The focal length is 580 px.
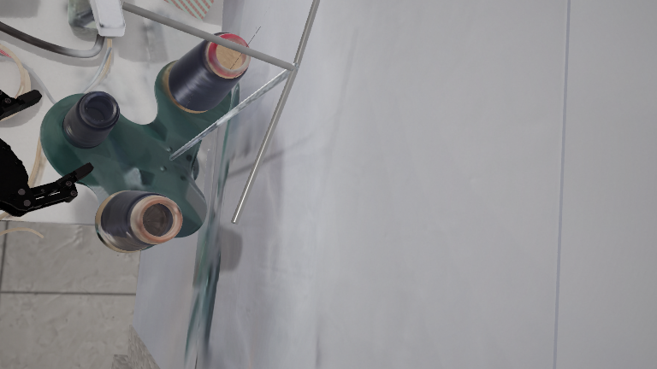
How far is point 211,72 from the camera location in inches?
22.20

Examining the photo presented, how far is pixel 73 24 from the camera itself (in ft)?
2.362

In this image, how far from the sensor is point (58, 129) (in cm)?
64.8

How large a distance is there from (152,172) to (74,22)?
22.0cm

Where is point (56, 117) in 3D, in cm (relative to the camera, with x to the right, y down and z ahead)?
(-30.5, -7.5, 64.8)

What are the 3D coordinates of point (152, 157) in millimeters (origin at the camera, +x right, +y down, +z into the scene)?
(-210, -32, 688)

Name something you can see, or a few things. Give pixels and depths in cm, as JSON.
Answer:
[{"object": "white power adapter", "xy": [113, 22], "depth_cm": 68.4}, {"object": "black thread cone", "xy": [92, 130], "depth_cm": 54.9}, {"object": "green thread stand", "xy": [174, 147], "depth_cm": 70.0}]

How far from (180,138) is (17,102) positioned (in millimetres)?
218

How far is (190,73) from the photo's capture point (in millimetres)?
599

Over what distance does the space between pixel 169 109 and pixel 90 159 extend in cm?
10.9

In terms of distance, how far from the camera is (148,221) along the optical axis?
58.4cm

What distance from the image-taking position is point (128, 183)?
675 mm

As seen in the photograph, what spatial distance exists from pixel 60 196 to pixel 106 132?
9.3cm

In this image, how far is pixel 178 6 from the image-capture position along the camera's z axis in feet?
2.657

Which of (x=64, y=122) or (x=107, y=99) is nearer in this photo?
(x=107, y=99)

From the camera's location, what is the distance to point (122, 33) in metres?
0.714

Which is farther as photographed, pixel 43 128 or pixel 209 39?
pixel 43 128
